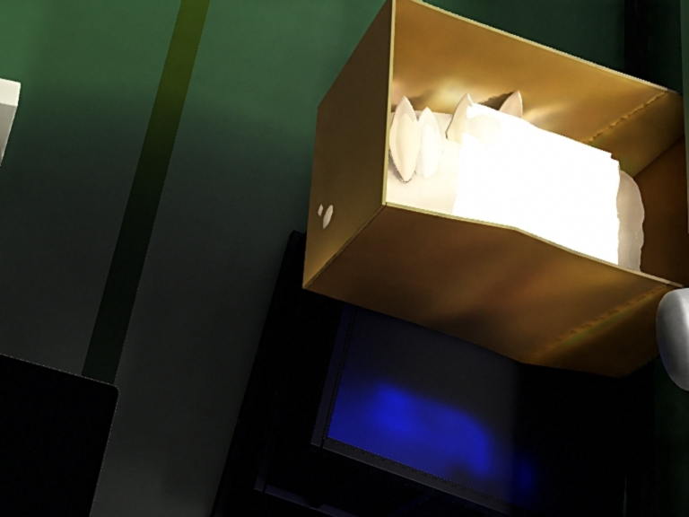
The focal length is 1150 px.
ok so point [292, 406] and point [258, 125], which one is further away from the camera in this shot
point [258, 125]
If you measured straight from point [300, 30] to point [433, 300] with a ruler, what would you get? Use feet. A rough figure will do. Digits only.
3
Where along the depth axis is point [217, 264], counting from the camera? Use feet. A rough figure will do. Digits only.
6
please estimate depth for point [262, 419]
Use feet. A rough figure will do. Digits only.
6
